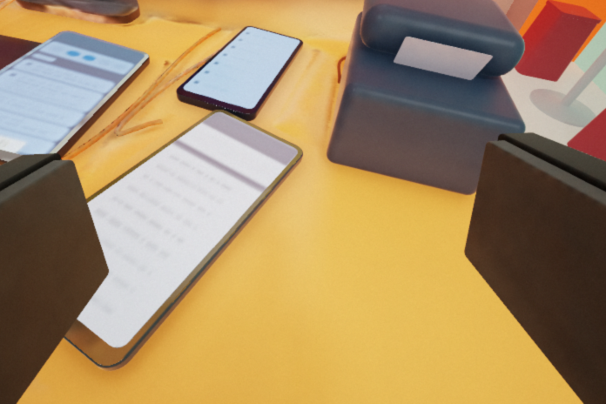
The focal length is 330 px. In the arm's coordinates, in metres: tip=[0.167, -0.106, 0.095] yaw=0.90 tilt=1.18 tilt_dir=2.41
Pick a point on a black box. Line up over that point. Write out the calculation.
Black box: pixel (402, 53)
Spot straight below the gripper: (254, 368)
Gap right in the picture ≈ 0.091 m
Gap up in the picture ≈ 0.172 m
Picture right, in the arm's axes = (cos(yaw), sin(yaw)) = (cos(0.90), sin(0.90)) = (0.622, 0.783)
Picture up, in the arm's axes = (-sin(yaw), cos(yaw)) = (-0.783, 0.622)
Move = gap right × picture right + gap up × picture up = 0.091 × (0.622, 0.783) + 0.172 × (-0.783, 0.622) = (-0.078, 0.178) m
Target = tip + move = (0.167, -0.106) + (-0.078, 0.178) = (0.089, 0.072) m
Length of the move = √((-0.078)² + 0.178²) = 0.194 m
Lined up already (within 0.02 m)? 0.194 ≥ 0.02, so no
